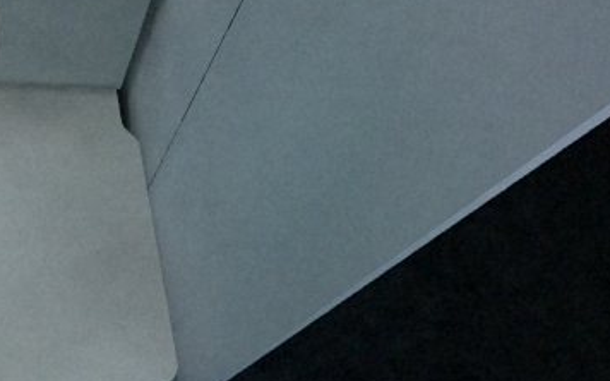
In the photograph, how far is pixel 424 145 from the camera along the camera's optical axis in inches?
18.69

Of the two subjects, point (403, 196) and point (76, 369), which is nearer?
point (403, 196)

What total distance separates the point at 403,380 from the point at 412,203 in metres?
1.756

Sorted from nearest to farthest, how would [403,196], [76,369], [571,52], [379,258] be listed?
[571,52], [403,196], [379,258], [76,369]

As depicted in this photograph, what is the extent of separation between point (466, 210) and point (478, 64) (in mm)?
110

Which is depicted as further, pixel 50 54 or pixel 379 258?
pixel 50 54

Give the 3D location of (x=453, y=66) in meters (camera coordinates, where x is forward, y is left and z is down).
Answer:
(0.442, -0.112, -0.095)

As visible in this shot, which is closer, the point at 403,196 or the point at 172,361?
the point at 403,196

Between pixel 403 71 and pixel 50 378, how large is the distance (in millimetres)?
761

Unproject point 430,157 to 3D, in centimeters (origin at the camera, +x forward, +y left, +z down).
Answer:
(46.9, -10.0, -2.8)

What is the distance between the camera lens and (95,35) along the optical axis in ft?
3.511

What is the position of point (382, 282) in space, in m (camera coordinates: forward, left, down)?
(2.273, -0.291, 0.341)

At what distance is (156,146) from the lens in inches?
43.22

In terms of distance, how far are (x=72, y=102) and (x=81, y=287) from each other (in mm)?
399

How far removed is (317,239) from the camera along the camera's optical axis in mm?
619

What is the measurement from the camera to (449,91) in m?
0.447

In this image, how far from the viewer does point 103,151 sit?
1.150 m

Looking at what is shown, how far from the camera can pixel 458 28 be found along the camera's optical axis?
435 millimetres

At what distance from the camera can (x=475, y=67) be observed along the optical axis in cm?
42.4

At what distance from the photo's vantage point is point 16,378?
90.1 cm

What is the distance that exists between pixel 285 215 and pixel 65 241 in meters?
0.545

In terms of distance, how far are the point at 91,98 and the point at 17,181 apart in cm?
24.7

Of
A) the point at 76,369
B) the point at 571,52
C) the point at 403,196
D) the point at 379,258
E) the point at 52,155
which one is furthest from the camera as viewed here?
the point at 52,155
